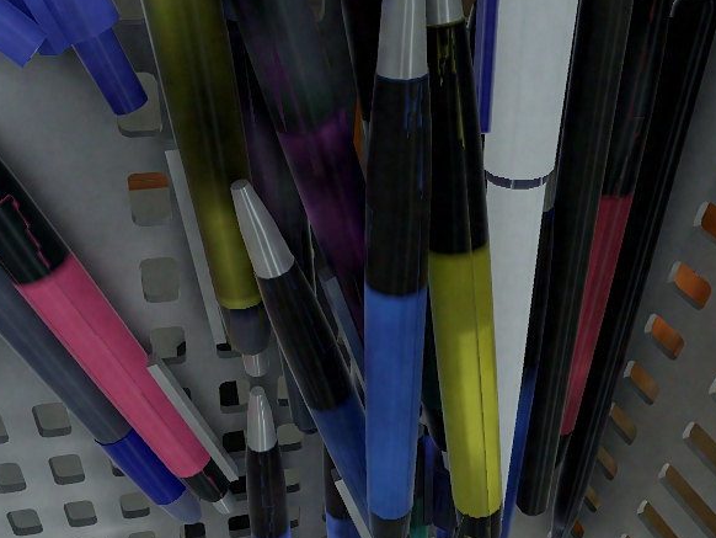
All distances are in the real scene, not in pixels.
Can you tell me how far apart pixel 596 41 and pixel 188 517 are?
0.143 meters

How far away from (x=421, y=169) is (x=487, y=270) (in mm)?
26

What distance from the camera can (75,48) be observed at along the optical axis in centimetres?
9.0

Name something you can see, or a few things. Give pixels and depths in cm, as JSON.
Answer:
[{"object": "blue pen", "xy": [268, 245], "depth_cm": 11.1}]

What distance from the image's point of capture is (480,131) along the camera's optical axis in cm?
10.4

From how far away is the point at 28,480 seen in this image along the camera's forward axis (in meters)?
0.159

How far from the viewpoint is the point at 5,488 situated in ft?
0.527

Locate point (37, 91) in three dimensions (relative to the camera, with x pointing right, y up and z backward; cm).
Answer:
(-5.0, 2.8, -10.4)

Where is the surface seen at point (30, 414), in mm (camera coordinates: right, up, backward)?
(-72, -32, -146)

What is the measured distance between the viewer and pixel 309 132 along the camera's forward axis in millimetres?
97

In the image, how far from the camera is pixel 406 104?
3.59 inches

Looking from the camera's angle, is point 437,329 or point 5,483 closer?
point 437,329

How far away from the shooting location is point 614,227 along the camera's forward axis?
5.15 inches

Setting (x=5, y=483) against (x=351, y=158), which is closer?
(x=351, y=158)

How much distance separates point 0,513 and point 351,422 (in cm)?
9.4

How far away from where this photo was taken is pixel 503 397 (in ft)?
0.446

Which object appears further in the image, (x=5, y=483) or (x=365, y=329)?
(x=5, y=483)

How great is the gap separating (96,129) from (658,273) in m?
0.116
